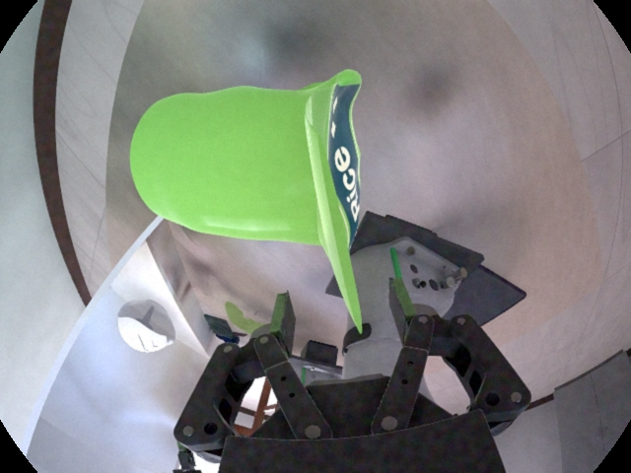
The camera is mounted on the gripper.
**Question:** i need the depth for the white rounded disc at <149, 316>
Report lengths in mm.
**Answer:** I'd estimate 617 millimeters.

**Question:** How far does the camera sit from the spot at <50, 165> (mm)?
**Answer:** Roughly 478 millimeters.

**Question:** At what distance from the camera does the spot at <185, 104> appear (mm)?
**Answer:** The depth is 286 millimeters.

